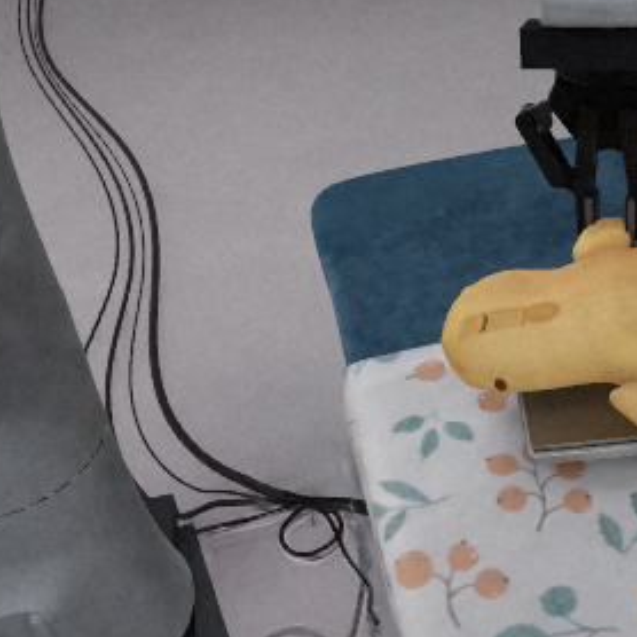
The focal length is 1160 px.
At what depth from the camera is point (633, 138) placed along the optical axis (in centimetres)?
75.2

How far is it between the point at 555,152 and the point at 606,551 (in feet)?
0.903

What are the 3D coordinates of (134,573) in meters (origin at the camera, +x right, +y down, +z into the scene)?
(-0.101, 0.141, 0.668)

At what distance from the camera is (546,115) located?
30.68 inches

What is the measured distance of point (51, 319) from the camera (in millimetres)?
574

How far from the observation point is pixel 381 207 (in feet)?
3.529

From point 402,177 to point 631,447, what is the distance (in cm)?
44.0

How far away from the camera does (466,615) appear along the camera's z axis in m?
0.685

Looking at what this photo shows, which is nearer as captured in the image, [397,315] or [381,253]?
[397,315]

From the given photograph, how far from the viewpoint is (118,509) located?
2.140 feet

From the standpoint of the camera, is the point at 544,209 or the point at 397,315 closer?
the point at 397,315

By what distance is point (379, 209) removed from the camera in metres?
1.073

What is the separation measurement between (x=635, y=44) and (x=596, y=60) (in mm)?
25

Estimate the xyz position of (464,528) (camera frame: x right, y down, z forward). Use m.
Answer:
(0.092, 0.131, 0.739)

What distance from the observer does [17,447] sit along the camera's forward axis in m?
0.584

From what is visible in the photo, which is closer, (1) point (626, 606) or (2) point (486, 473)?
(1) point (626, 606)

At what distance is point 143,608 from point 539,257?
0.457 m
